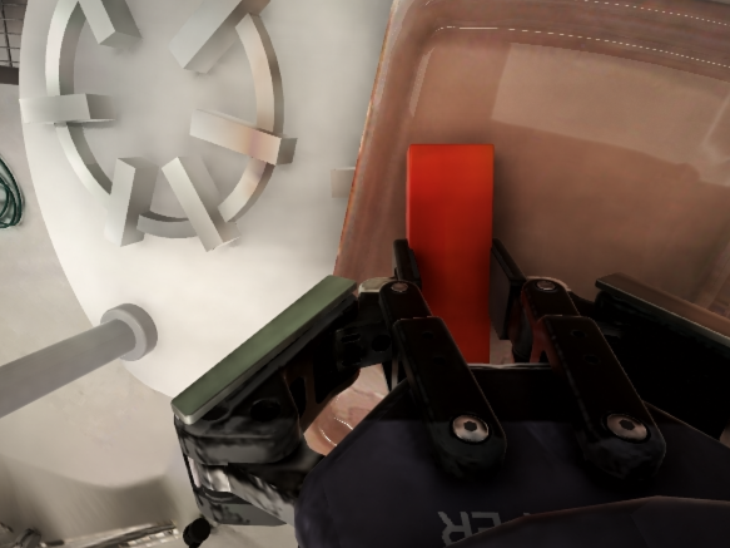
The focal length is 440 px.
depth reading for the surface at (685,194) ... 6.1 inches
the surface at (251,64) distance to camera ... 7.8 inches
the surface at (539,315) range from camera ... 4.4 inches
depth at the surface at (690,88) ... 5.7 inches
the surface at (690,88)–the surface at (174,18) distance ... 8.5 inches
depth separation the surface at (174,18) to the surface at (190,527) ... 32.2 inches
